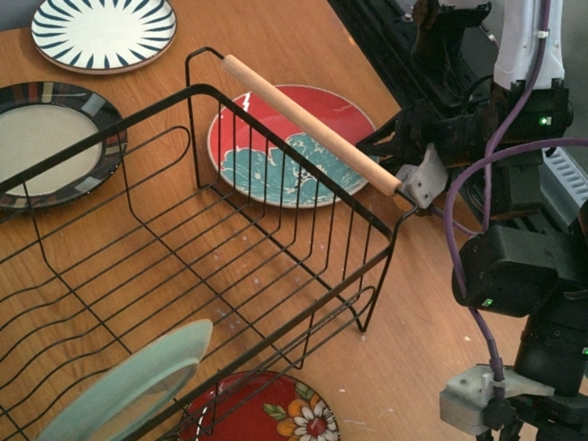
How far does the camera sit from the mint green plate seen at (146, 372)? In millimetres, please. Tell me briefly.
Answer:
Roughly 776 mm.
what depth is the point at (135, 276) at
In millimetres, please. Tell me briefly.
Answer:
About 1045 mm from the camera.
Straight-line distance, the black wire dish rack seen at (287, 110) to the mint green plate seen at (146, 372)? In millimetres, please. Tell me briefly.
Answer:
Around 332 mm, point to point.
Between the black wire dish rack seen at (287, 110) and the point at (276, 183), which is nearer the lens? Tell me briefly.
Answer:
The black wire dish rack seen at (287, 110) is closer to the camera.
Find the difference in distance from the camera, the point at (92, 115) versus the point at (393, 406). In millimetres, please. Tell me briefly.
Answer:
Depth difference is 232 mm.
